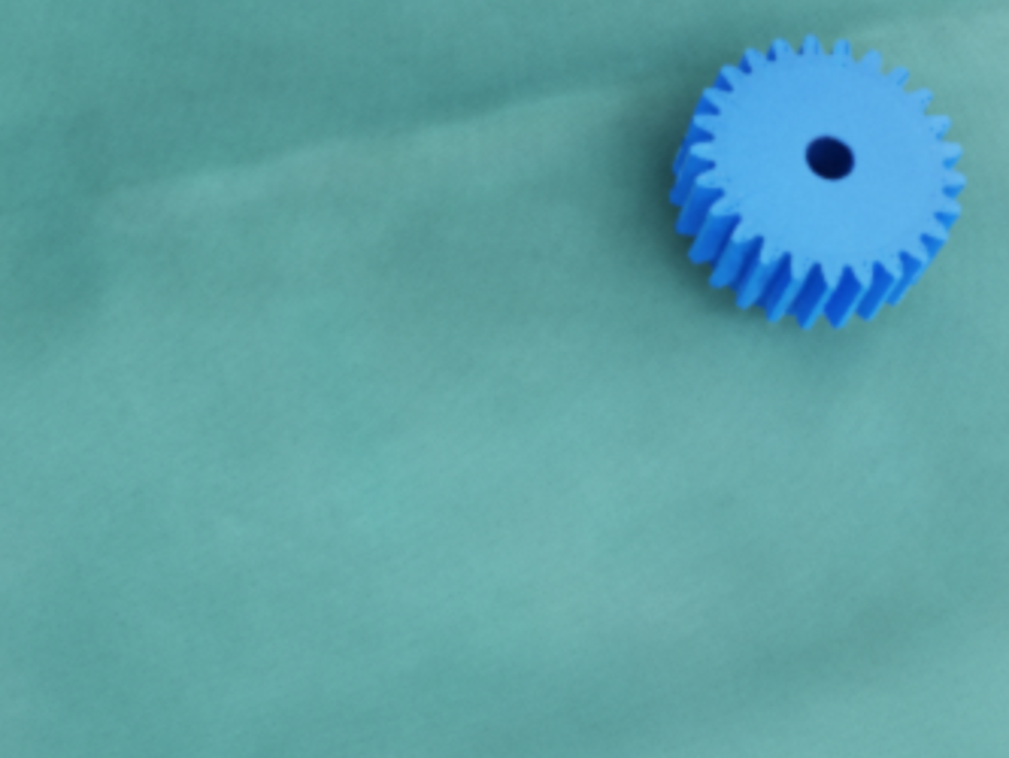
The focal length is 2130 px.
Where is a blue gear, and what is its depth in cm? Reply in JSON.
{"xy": [859, 198], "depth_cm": 60.1}
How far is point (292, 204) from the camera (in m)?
0.612
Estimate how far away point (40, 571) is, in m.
0.552
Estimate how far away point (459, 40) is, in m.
0.647
